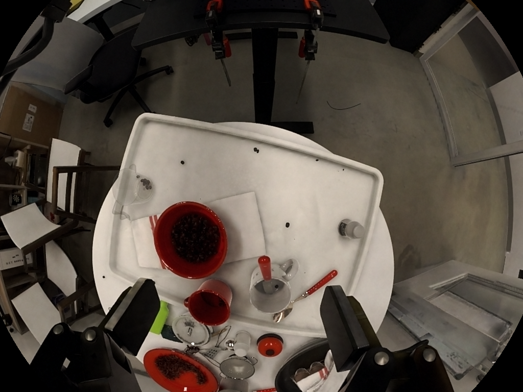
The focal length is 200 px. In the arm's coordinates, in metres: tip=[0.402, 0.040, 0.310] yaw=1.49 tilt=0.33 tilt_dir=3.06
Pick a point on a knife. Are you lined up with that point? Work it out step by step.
Knife: pixel (265, 267)
Going straight down, the gripper lands at: (255, 222)
Error right in the image ≈ 0.018 m
Error up in the image ≈ -0.051 m
Image right, in the arm's axes = (cos(yaw), sin(yaw)) = (cos(1.49), sin(1.49)) = (0.081, 0.997)
Image up, in the arm's axes = (-sin(yaw), cos(yaw)) = (-0.997, 0.081)
Move = error right · image right + error up · image up = 0.018 · (0.081, 0.997) + (-0.051) · (-0.997, 0.081) = (0.052, 0.014) m
Target = tip + move = (0.402, 0.040) + (0.052, 0.014) = (0.454, 0.054) m
Length of the move = √(0.052² + 0.014²) = 0.054 m
Lined up (within 0.02 m)? 0.054 ≥ 0.02, so no
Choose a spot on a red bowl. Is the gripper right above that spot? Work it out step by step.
Red bowl: pixel (177, 263)
Going straight down, the gripper lands at: (255, 222)
Error right in the image ≈ -0.174 m
Error up in the image ≈ -0.092 m
Image right, in the arm's axes = (cos(yaw), sin(yaw)) = (cos(1.49), sin(1.49)) = (0.081, 0.997)
Image up, in the arm's axes = (-sin(yaw), cos(yaw)) = (-0.997, 0.081)
Move = error right · image right + error up · image up = -0.174 · (0.081, 0.997) + (-0.092) · (-0.997, 0.081) = (0.078, -0.181) m
Target = tip + move = (0.402, 0.040) + (0.078, -0.181) = (0.480, -0.141) m
Length of the move = √(0.078² + (-0.181)²) = 0.197 m
Lined up (within 0.02 m)? 0.197 ≥ 0.02, so no
